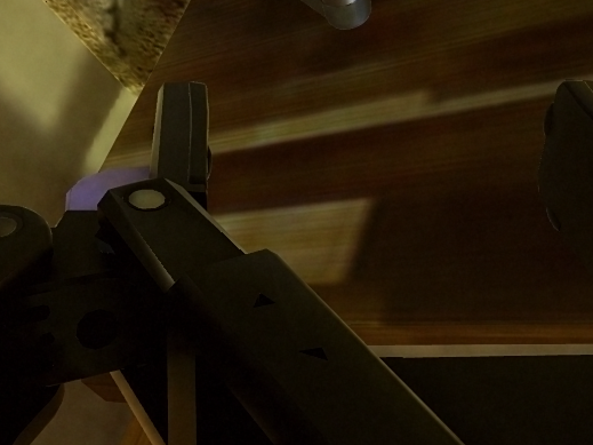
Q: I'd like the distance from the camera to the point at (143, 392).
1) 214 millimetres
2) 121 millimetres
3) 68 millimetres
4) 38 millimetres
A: 2
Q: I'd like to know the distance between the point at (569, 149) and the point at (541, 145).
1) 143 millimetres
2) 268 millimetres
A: 2
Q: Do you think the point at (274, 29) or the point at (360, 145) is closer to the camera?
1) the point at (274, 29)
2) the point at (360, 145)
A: 2
